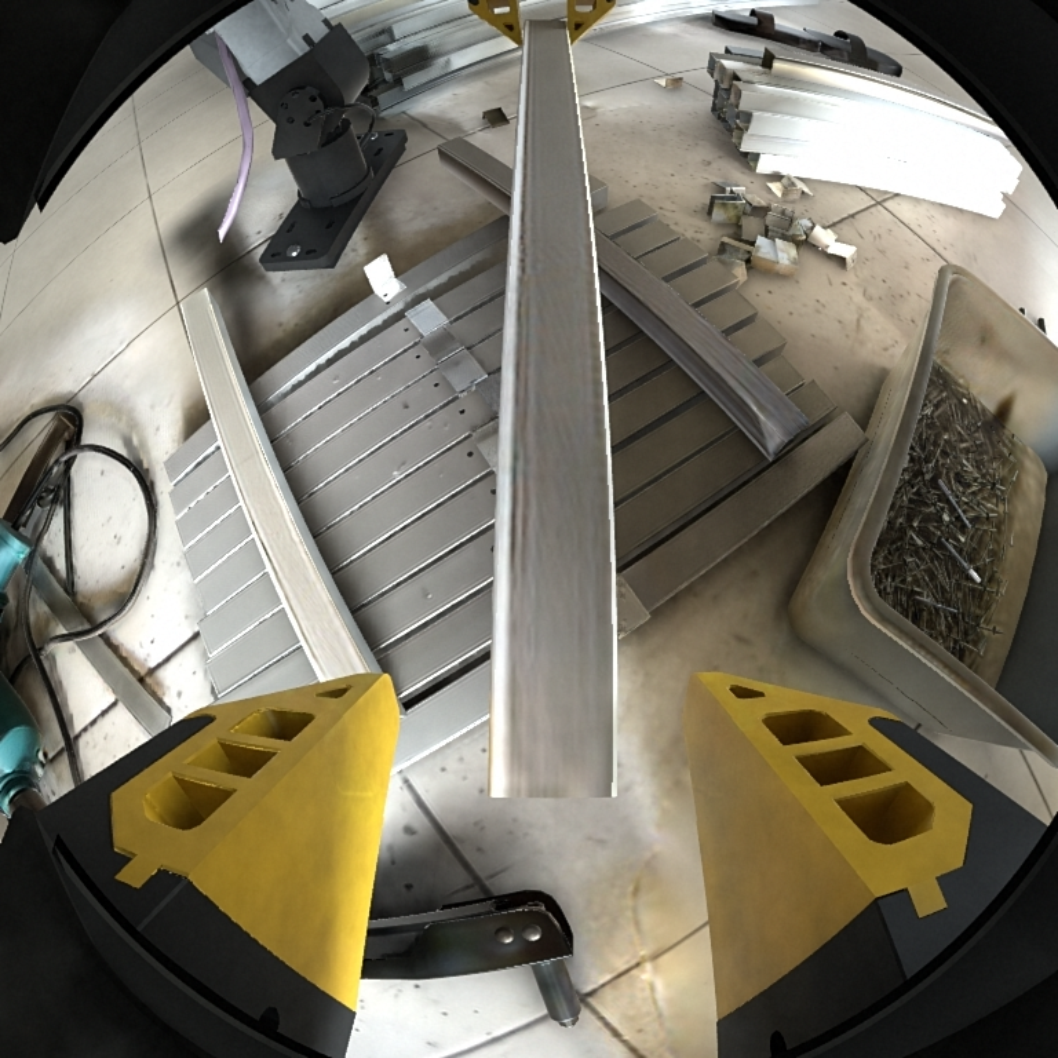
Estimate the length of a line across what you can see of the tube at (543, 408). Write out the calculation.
Physical span: about 2.3 cm
Endpoints: (500, 408), (607, 408)
Span in pixels = 607 - 500 = 107 px
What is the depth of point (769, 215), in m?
0.332
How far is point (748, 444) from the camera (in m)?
0.266
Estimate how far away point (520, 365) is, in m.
0.113
